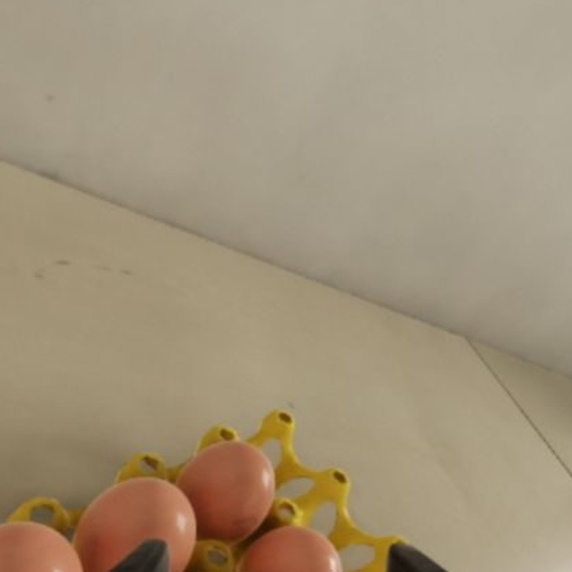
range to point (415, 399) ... 49.5 cm
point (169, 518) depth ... 15.7 cm
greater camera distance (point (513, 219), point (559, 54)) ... point (513, 219)
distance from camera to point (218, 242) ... 53.2 cm
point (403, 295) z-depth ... 65.3 cm
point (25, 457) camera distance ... 22.5 cm
